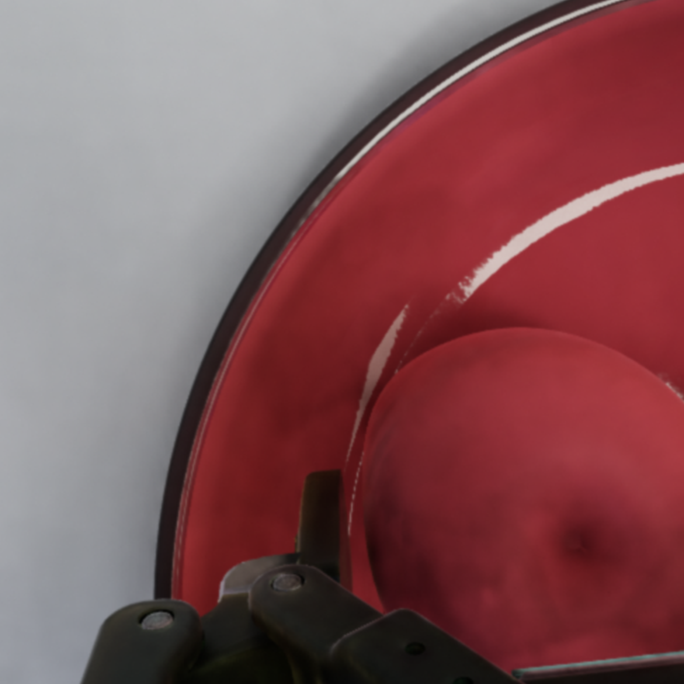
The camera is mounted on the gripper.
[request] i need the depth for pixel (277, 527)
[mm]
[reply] Looks like 222 mm.
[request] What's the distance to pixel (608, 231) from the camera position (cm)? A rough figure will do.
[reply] Somewhere near 23 cm.
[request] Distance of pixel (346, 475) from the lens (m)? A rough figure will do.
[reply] It's 0.23 m away.
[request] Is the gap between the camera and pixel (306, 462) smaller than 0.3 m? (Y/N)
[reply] Y
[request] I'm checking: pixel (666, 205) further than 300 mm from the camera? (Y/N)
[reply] N
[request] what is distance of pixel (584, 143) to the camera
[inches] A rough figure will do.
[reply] Somewhere near 9 in.
